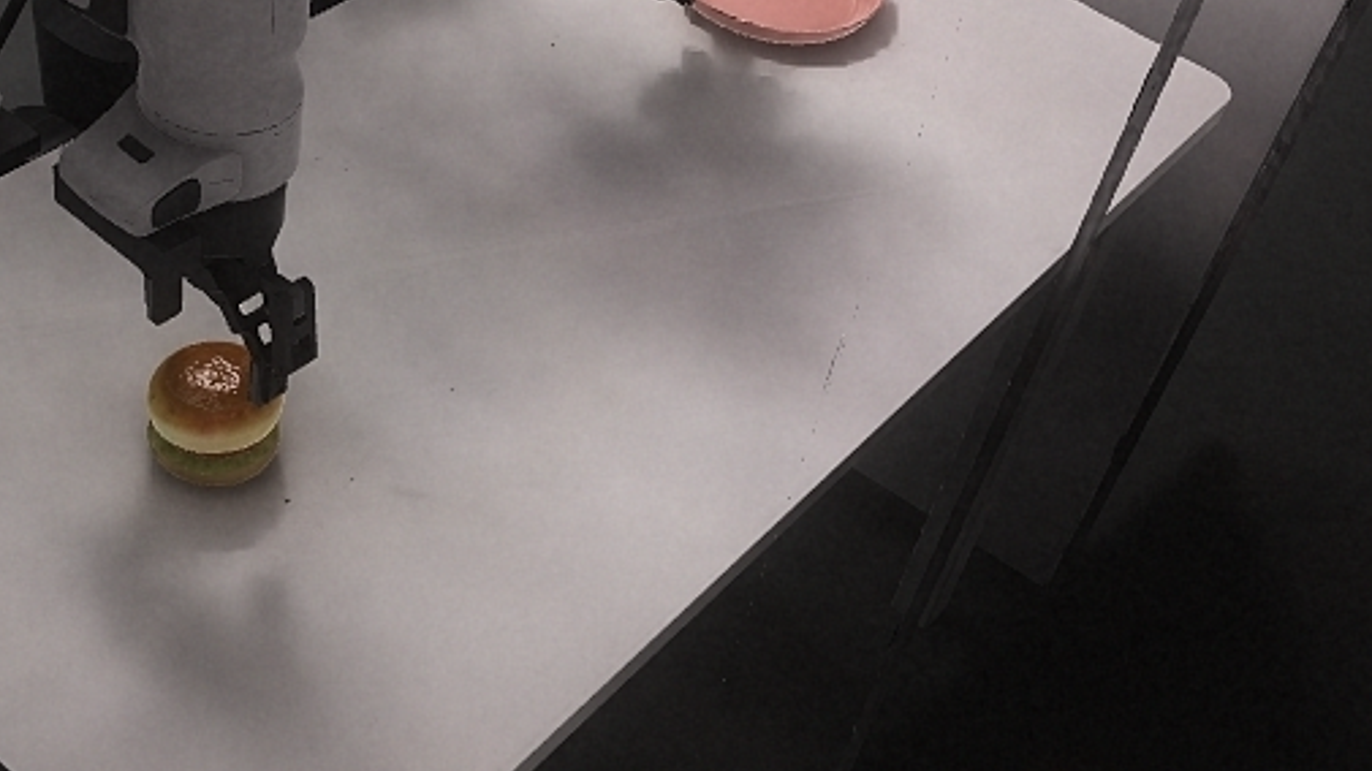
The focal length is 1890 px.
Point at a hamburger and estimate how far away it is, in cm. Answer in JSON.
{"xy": [210, 416], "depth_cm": 114.7}
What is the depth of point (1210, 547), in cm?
234.3
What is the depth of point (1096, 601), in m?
2.251
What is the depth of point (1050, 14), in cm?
172.5
